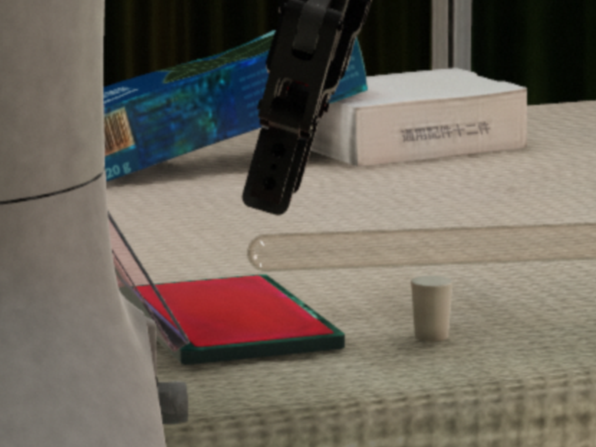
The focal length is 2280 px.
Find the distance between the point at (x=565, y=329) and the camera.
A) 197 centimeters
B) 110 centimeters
B) 110 centimeters

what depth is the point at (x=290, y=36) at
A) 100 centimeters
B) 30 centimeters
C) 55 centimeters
A) 100 centimeters

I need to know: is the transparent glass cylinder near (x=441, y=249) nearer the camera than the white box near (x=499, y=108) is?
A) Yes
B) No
A) Yes

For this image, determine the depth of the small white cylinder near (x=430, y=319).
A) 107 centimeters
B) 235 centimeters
A) 107 centimeters

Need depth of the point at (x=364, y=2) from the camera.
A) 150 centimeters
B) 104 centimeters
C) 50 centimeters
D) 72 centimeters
B) 104 centimeters

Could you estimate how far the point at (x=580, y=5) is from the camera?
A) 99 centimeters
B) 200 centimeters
B) 200 centimeters

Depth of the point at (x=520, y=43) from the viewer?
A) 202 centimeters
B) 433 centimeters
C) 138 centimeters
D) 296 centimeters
A) 202 centimeters

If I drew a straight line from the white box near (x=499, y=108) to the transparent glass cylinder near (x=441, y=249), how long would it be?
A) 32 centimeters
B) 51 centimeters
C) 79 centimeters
A) 32 centimeters

